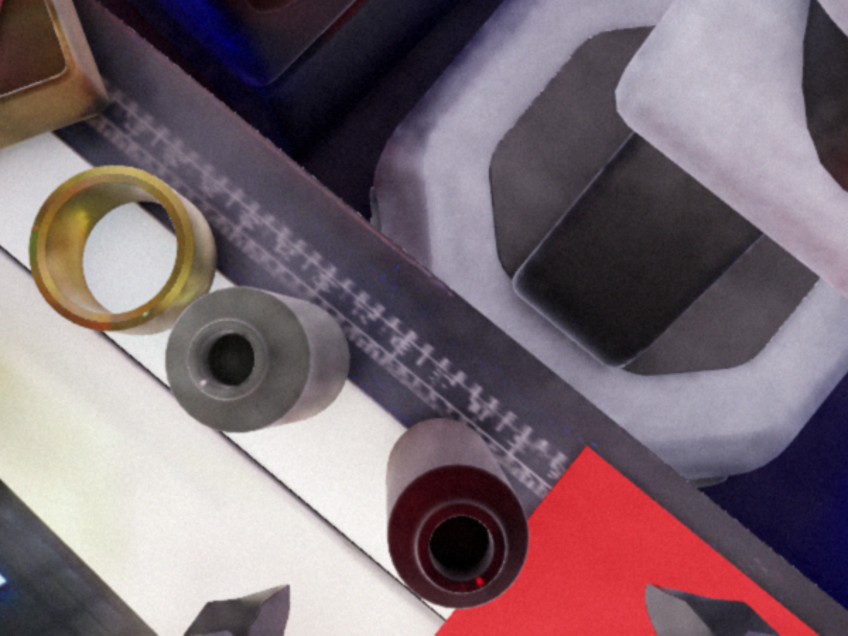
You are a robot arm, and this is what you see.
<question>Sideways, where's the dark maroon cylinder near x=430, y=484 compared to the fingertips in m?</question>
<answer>0.009 m left</answer>
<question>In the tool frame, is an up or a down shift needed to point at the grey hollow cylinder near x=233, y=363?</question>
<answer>Up</answer>
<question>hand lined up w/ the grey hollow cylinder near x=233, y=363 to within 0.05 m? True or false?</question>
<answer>False</answer>
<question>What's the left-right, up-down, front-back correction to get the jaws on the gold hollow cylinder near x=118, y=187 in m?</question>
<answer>0.156 m left, then 0.126 m up, then 0.196 m forward</answer>
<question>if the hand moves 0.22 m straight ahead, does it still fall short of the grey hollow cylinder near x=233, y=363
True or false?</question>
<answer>False</answer>
